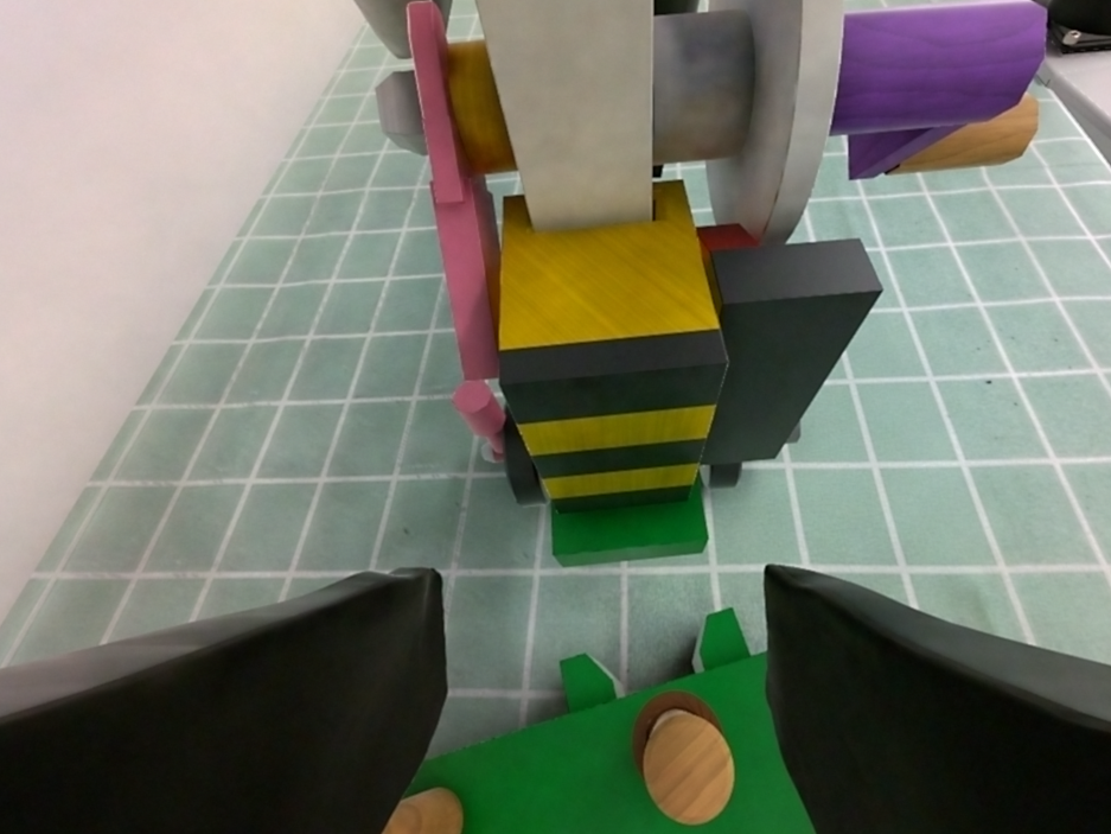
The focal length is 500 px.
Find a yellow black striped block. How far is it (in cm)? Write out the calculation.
Position in the image: (645, 320)
Edge pixels: (499, 358), (721, 336)
Apparent size = √((721 - 499)² + (358 - 336)²) = 223 px
Physical size ≈ 3.2 cm
Depth = focal length × physical size / apparent size = 500 × 3.2 / 223 = 7.2 cm
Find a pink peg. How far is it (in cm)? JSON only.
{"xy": [471, 407], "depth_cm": 18.2}
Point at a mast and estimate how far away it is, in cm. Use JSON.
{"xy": [528, 113], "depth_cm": 6.7}
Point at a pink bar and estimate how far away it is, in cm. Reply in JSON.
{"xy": [459, 236], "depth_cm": 8.4}
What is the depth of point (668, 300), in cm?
7.4
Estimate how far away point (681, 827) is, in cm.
13.6
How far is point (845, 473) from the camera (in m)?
0.232
